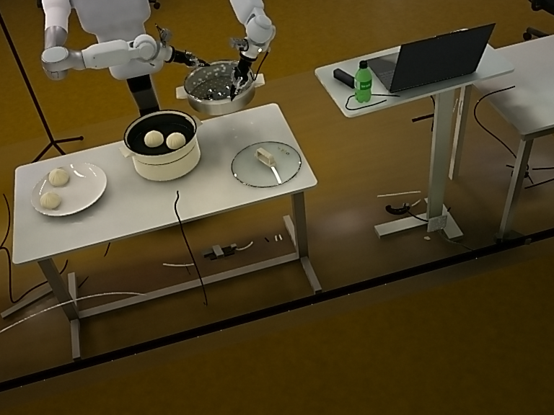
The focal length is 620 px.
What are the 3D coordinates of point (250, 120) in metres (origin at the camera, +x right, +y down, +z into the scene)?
(-0.118, -0.387, 2.778)

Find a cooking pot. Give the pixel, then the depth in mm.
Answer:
[177,119], 2637 mm

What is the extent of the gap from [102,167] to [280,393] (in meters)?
1.216

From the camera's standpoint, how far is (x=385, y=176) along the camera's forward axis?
139.09 inches

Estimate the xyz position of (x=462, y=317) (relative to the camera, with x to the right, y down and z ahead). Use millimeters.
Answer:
(824, 489, 2829)

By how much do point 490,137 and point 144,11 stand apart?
83.91 inches

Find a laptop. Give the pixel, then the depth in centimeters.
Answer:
[421,71], 240.9 centimeters

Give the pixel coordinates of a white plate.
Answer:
(84, 188)

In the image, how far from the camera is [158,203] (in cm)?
244.2

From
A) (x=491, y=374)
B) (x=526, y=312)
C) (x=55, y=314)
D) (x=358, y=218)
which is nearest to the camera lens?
(x=491, y=374)

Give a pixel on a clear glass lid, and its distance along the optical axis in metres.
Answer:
(257, 158), 2.548 metres

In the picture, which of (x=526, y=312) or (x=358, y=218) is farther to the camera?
(x=358, y=218)

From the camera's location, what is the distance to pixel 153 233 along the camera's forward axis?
336.3 cm

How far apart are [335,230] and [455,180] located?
29.16 inches

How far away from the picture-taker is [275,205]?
11.280 ft

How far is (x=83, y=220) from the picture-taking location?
241.1 centimetres

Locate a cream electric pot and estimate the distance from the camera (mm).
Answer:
(160, 170), 2487 mm

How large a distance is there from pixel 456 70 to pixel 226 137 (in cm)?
97.5

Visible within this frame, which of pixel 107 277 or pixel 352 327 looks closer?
pixel 352 327

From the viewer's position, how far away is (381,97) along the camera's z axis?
246.3 cm

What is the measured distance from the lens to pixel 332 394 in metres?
2.608

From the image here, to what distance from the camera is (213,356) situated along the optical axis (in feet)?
9.130
